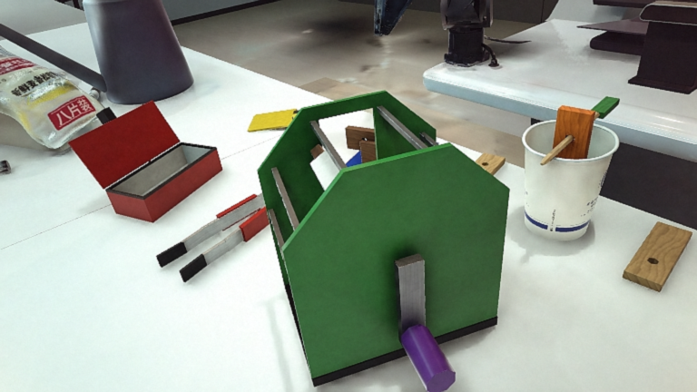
The white paper cup located at (562, 207) is at a depth of 38.0 cm.
Looking at point (579, 113) and the yellow panel located at (271, 121), the one further back is the yellow panel located at (271, 121).
The red box located at (140, 142) lies at roughly 54.3 cm from the camera.
